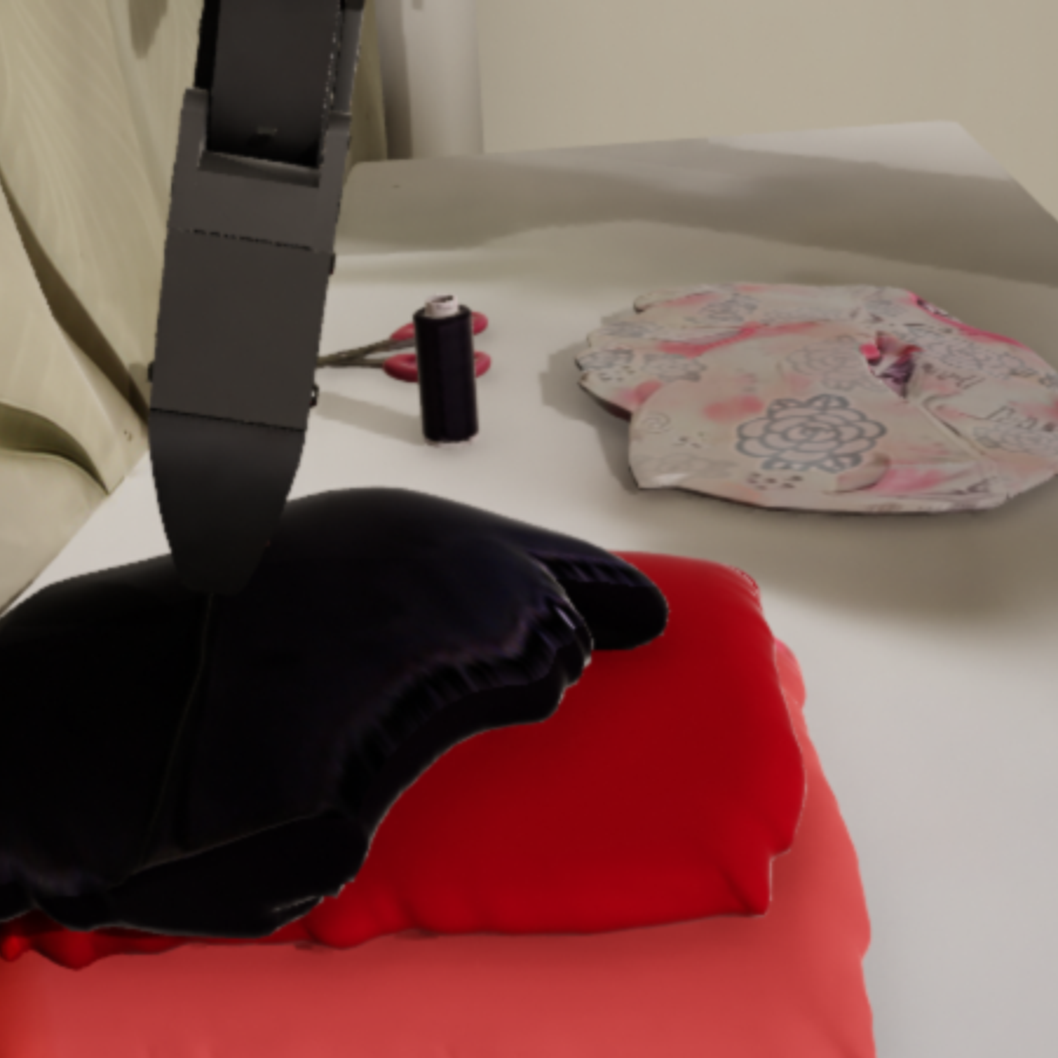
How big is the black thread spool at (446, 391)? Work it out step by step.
Real size ≈ 6.1 cm
Edges: (441, 293), (450, 447)
Size in the image = √((450 − 441)² + (447 − 293)²) = 154 px
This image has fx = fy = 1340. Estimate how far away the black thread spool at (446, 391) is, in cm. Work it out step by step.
Depth = focal length × real size / size in the image = 1340 × 6.1 / 154 = 53.1 cm
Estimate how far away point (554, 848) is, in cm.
25.7
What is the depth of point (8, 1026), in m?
0.257
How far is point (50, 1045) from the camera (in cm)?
25.3
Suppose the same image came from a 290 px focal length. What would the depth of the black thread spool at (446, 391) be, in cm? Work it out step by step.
Depth = focal length × real size / size in the image = 290 × 6.1 / 154 = 11.5 cm
